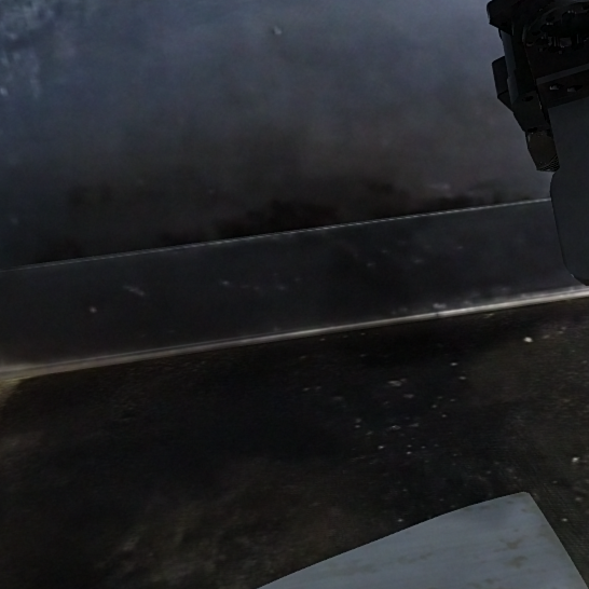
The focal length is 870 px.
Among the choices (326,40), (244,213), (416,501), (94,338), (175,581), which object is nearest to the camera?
(175,581)

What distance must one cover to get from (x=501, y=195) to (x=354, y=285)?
202mm

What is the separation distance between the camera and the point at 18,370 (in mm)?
519

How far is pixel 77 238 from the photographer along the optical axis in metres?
0.651

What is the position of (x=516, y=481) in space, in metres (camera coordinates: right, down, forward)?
(0.097, 0.081, 0.367)

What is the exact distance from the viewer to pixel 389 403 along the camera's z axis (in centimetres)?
43.8

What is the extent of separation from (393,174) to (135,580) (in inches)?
15.25

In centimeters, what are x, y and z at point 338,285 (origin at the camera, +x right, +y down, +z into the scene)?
(2.6, -0.5, 51.2)

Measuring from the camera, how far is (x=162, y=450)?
1.405ft

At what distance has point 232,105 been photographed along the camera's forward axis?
62.1 cm

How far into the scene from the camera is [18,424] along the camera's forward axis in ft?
1.539

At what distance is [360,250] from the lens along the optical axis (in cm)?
50.5

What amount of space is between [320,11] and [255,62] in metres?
0.054

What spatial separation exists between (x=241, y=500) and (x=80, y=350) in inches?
6.95

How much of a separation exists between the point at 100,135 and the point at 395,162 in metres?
0.203

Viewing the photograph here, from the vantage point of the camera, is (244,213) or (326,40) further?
(244,213)

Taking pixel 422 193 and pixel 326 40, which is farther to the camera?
pixel 422 193

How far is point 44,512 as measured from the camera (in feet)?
1.296

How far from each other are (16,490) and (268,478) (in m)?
0.118

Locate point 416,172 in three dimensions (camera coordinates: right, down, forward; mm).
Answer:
(91, -89, 648)

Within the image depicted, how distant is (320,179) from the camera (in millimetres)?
645

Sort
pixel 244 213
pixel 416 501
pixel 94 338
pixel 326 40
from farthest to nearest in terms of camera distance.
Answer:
pixel 244 213 → pixel 326 40 → pixel 94 338 → pixel 416 501
